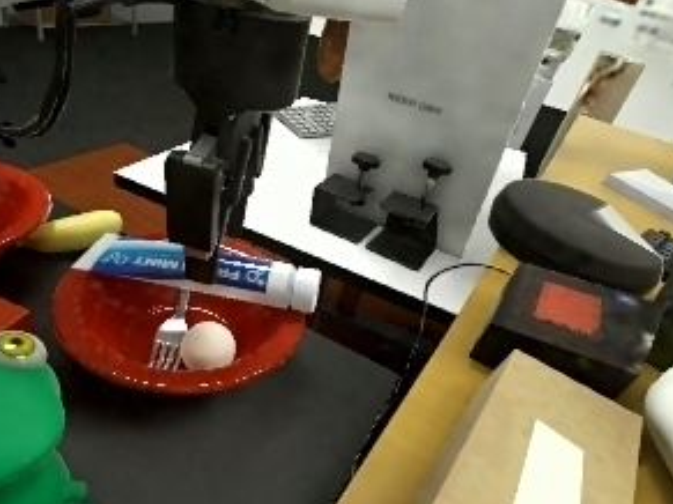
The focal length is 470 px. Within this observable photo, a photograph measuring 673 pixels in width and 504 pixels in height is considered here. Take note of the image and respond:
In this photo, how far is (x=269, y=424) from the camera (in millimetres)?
316

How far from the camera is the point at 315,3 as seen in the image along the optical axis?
18.6 centimetres

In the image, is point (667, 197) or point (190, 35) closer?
point (190, 35)

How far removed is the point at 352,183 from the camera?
78.1 cm

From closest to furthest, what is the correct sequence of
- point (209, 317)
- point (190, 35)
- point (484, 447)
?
point (190, 35), point (484, 447), point (209, 317)

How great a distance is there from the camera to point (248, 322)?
0.38 metres

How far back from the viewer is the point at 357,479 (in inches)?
10.50

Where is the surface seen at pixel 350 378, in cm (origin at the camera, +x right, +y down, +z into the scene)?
(0.9, 10.4, 37.3)

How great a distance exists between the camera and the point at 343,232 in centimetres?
75.3

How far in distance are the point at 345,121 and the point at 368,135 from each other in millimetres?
43

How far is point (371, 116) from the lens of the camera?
734 millimetres

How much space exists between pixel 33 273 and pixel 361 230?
1.630ft

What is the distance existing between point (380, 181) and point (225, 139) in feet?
1.77

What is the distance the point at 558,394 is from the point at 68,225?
1.361 ft

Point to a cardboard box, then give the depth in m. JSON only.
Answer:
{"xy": [549, 475], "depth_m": 0.255}

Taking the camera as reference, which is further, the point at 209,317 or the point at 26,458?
the point at 209,317

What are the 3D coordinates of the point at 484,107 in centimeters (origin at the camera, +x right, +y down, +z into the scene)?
(19.3, -19.0, 66.6)

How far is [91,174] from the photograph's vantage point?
202.5 cm
